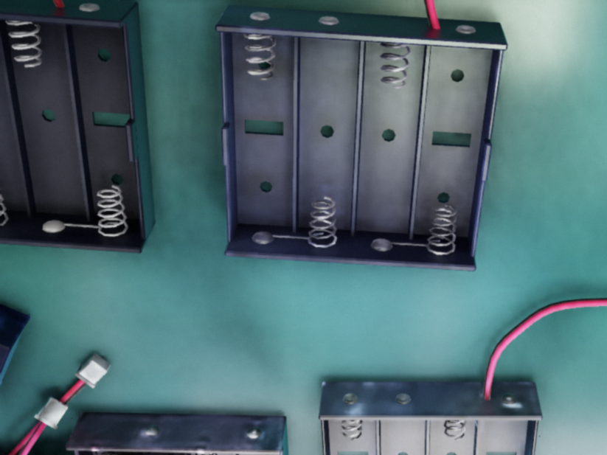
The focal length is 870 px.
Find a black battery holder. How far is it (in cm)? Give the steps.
Pixel: (386, 217)
Edges: (222, 122), (491, 138)
Span in the image = √((491 − 222)² + (138 − 122)²) = 269 px
True span ≈ 6.4 cm
Distance = focal length × true span / span in the image = 870 × 6.4 / 269 = 20.7 cm
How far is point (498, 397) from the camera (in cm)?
25.1
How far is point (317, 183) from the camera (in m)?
0.222
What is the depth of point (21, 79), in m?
0.208
